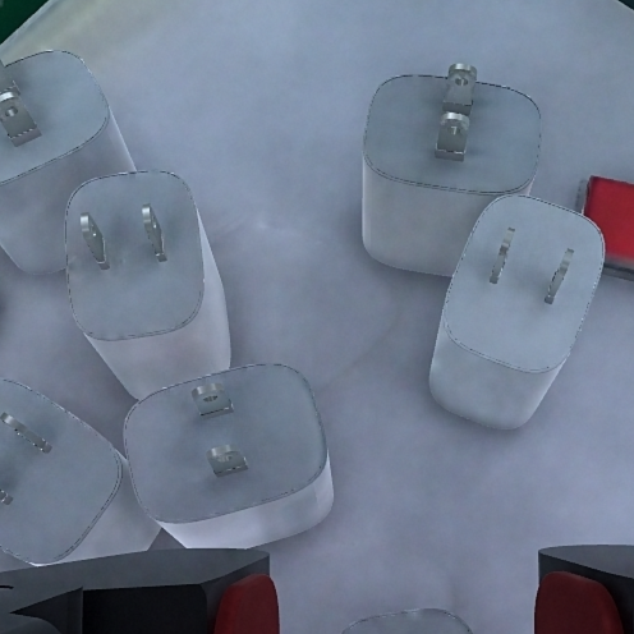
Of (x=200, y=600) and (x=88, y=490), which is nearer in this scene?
(x=200, y=600)

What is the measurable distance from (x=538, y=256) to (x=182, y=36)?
14.1 centimetres

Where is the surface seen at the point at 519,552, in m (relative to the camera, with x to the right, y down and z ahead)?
(0.050, 0.058, 0.231)

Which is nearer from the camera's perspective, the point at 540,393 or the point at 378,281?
the point at 540,393

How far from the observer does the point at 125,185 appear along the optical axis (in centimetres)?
22.1

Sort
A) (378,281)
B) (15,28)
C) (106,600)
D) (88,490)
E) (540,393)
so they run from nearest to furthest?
(106,600) < (88,490) < (540,393) < (378,281) < (15,28)

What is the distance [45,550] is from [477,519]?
10.4 centimetres

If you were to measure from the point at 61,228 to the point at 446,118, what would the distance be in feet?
0.339

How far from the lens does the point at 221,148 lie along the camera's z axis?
0.278 meters

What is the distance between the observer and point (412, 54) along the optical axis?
0.287m

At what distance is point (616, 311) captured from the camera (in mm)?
253

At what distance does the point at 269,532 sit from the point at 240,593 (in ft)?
0.305

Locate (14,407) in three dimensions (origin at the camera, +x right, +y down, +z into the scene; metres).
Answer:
(-0.063, 0.019, 0.202)

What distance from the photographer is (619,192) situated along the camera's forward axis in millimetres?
260

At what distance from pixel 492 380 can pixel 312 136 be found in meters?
0.102

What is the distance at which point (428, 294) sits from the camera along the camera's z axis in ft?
0.846

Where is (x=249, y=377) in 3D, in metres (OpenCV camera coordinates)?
(-0.014, 0.013, 0.202)

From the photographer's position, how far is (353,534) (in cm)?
23.5

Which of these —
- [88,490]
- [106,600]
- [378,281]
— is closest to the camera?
[106,600]

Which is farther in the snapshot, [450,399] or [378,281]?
[378,281]

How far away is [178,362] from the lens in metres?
0.224

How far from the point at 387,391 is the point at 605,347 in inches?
2.32

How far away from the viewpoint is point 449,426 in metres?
0.244
